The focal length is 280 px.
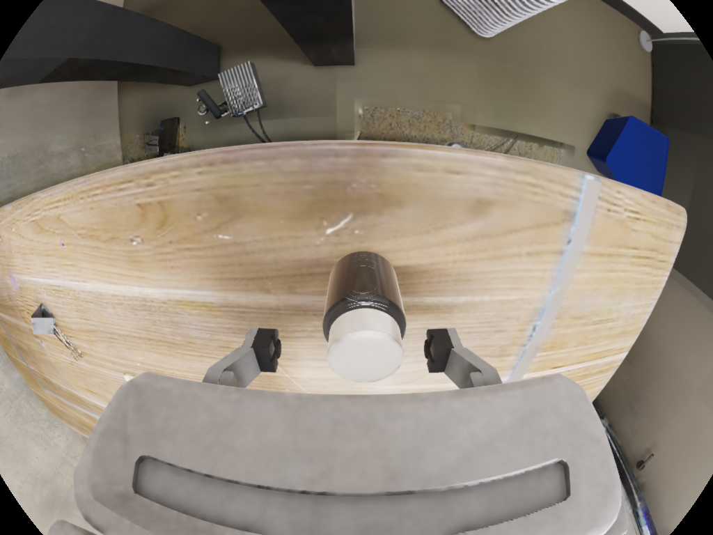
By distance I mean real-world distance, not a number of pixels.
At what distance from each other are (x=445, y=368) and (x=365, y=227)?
10.0 cm

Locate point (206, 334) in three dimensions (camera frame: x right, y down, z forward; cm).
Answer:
(-13.8, 6.2, 23.2)

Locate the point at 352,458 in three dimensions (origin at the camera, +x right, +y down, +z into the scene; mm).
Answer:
(-1, 57, 72)

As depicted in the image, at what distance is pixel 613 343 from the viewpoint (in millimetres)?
250

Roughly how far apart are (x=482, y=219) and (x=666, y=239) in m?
0.261

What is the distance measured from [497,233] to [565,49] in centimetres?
126.8

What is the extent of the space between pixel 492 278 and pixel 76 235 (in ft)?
1.260

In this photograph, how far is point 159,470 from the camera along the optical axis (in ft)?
0.199

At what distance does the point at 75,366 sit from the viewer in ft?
0.957

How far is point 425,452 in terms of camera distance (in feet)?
0.240

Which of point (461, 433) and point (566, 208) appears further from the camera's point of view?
point (566, 208)

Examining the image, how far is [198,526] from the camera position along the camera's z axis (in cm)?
4.5

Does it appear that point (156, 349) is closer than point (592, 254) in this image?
No

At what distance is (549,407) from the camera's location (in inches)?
3.18

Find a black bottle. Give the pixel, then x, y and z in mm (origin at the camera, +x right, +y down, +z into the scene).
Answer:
[363, 268], at (4, 1, 165)

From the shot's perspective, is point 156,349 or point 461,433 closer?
point 461,433

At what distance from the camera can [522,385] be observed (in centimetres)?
9.2

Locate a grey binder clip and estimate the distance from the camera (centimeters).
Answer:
[42,327], 22.5 centimeters

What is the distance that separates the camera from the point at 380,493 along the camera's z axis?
62 mm
